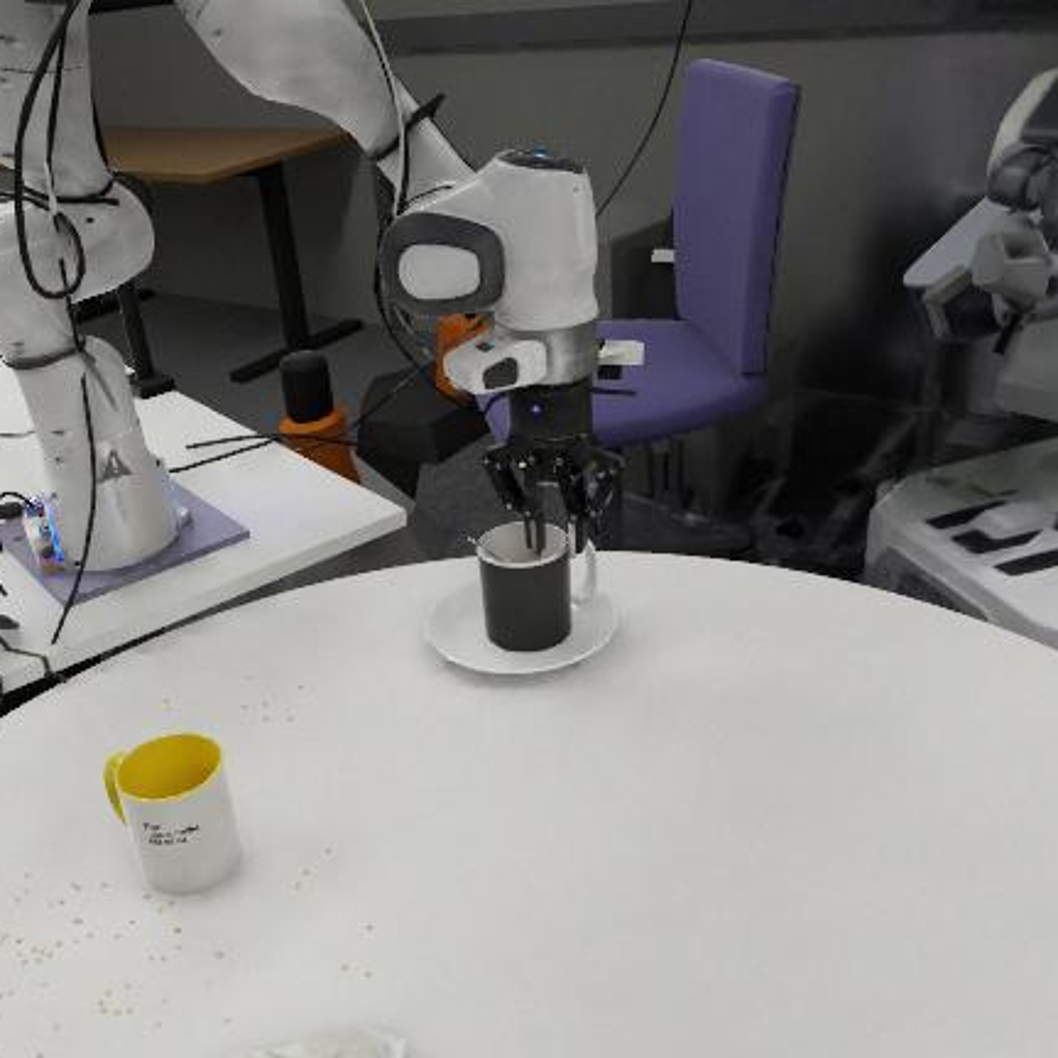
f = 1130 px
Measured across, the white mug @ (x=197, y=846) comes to 8.1 cm.
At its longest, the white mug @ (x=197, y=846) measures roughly 12.3 cm.
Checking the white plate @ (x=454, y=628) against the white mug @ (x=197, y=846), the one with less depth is the white mug.
